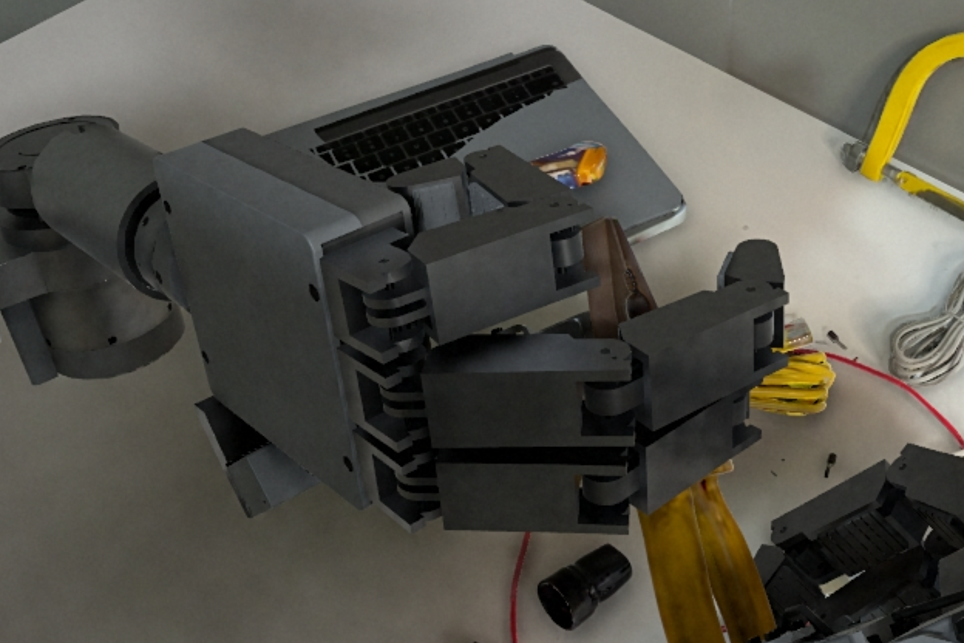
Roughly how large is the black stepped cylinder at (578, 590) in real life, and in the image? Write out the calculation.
Actual size ~ 4.9 cm
Edge pixels: (546, 612), (626, 559)
Size in pixels = sqrt((626 - 546)**2 + (612 - 559)**2) = 96 px
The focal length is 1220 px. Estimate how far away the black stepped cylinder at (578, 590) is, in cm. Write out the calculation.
Distance from the camera = focal length * actual size / size in pixels = 1220 * 4.9 / 96 = 62.3 cm
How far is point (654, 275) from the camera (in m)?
0.779
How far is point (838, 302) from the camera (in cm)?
75.1
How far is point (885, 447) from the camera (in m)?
0.675
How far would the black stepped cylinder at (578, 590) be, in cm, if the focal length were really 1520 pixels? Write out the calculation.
Distance from the camera = focal length * actual size / size in pixels = 1520 * 4.9 / 96 = 77.6 cm
